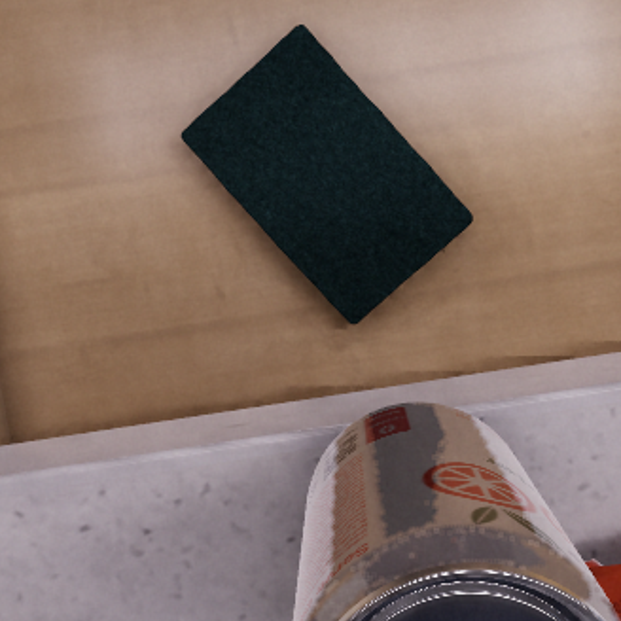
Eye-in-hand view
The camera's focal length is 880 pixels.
need width of the dark green sponge
Round it.
7 cm

Determine the length of the dark green sponge. Round it.
11 cm

please estimate depth for the dark green sponge
Round it.
36 cm

